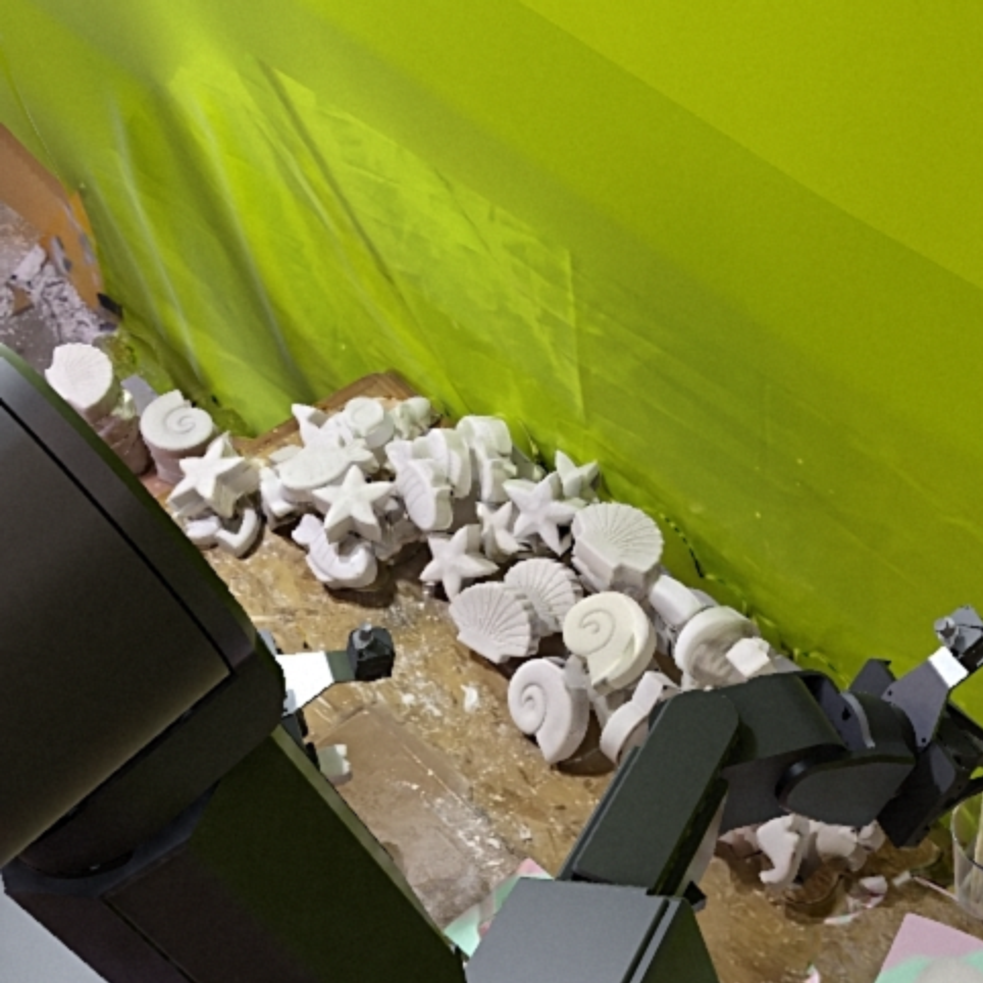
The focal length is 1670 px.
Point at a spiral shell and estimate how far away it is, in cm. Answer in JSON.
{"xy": [610, 651], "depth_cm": 125.3}
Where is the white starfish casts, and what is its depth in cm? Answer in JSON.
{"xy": [555, 514], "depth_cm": 130.4}
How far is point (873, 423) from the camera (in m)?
1.002
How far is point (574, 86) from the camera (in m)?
1.032
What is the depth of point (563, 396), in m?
1.332
